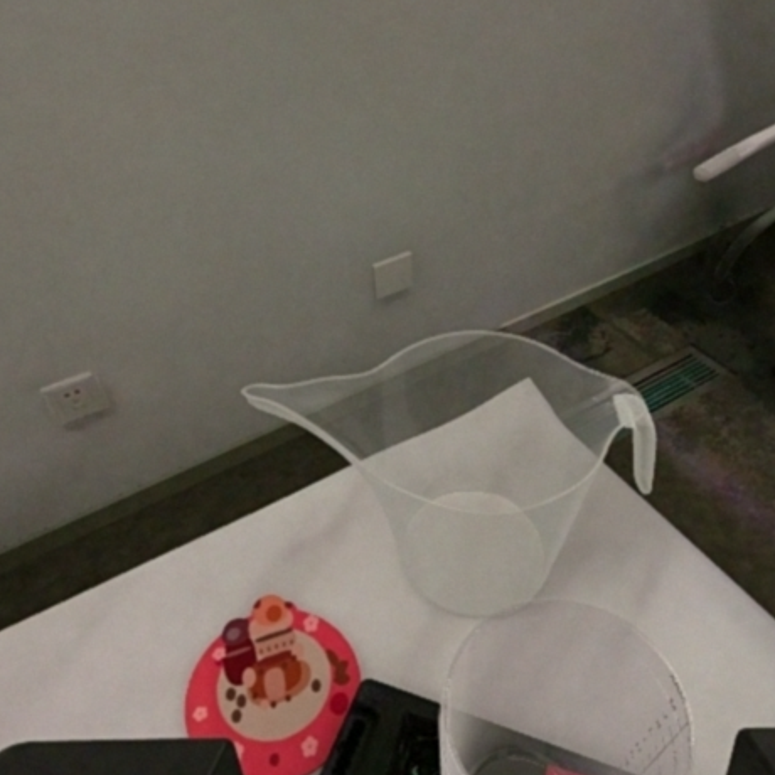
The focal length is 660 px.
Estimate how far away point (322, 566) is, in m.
0.488
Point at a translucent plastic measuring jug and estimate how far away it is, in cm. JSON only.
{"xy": [465, 497], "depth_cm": 52.8}
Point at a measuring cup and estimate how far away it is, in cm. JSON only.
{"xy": [577, 728], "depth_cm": 32.5}
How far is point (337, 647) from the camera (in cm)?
44.3
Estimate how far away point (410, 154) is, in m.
1.236
